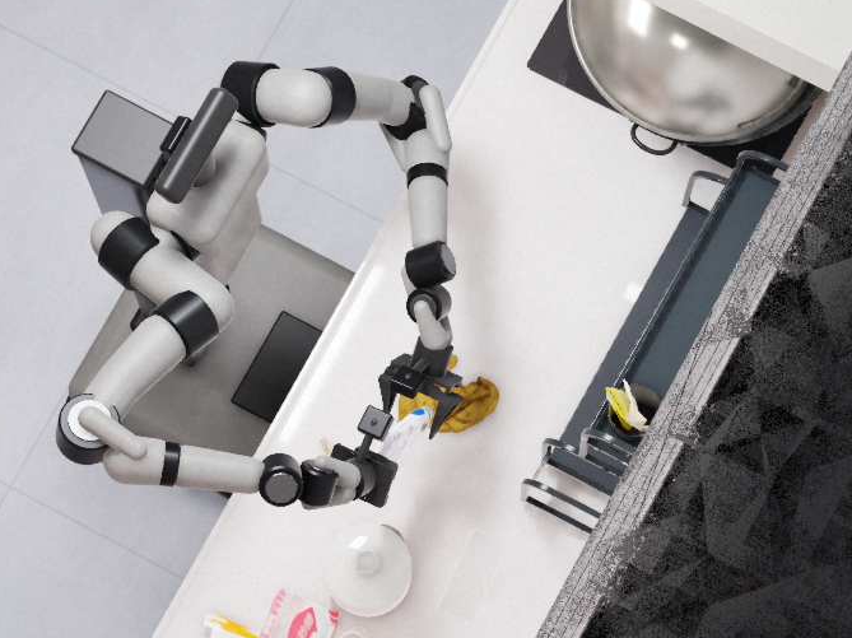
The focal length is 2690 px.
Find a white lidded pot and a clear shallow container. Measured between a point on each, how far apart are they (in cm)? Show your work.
White lidded pot: at (376, 571), depth ~ 419.8 cm
Clear shallow container: at (478, 567), depth ~ 429.9 cm
Offset across the image ~ 16.0 cm
Depth offset = 429.9 - 419.8 = 10.1 cm
Straight-line distance = sqrt(offset across the image**2 + depth offset**2) = sqrt(16.0**2 + 10.1**2) = 18.9 cm
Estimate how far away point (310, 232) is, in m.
5.266
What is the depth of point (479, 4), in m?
5.362
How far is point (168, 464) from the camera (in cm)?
382.8
